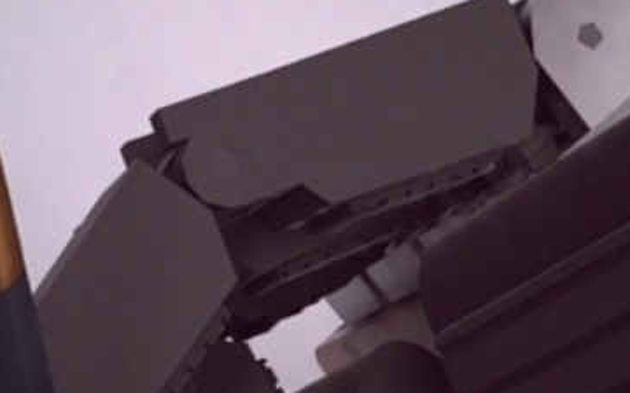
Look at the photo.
- In this picture, how far from the camera is the spot at <328, 227> (cm)? Just the number.
= 20.9
- How far does the spot at <510, 364> lie from the point of view of this shot (cm)? Just the number.
= 9.3
- what depth is the spot at <179, 56> at
Give it in cm. Just the number.
= 44.9
- What is the depth value of the spot at <550, 379> (cm)? Just the number.
= 9.1
- Compare the depth of the spot at <326, 131> and the spot at <16, 98>; which is closer to the camera?
= spot at <326, 131>
- How far off is the spot at <352, 390> from whoever took this picture (cm)? Just the number.
= 10.2
- Estimate how far the spot at <326, 131> lies from the spot at <16, 98> in the physical scene. Give it in cm. Just the number.
= 23.5
